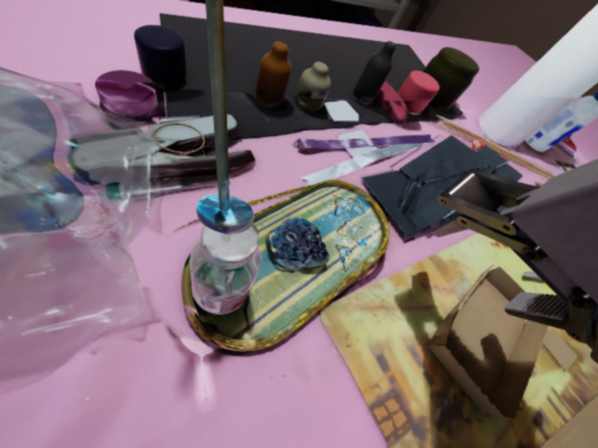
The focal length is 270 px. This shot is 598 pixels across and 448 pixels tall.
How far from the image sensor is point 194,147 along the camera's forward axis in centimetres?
30.6

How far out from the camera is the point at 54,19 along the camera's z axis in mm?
350

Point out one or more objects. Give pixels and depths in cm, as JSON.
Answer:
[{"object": "dark blue ornament", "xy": [291, 252], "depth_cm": 25.1}, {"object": "small clear bottle", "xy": [225, 269], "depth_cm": 15.2}, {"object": "purple ribbon strip", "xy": [322, 145], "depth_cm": 37.2}, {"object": "white cylinder", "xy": [545, 100], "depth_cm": 46.8}, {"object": "brown cardboard box", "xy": [475, 354], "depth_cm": 27.0}]

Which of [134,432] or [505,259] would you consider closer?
[134,432]

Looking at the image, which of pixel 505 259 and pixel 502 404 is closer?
pixel 502 404

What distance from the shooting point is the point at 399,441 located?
213mm

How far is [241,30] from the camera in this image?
18.85 inches

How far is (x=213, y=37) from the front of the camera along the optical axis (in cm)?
8.8

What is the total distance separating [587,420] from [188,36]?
2.263ft

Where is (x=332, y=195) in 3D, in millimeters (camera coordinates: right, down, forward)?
(40, -35, 327)

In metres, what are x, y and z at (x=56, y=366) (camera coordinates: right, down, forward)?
(-0.165, 0.097, 0.173)

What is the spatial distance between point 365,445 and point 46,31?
1.916ft

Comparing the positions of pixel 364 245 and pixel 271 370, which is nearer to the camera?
pixel 271 370

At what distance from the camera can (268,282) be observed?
9.64 inches

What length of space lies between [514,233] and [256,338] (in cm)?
19.4

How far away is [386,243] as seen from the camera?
1.001 ft

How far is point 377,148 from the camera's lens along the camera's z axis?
0.415m

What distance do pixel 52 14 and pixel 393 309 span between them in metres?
0.584
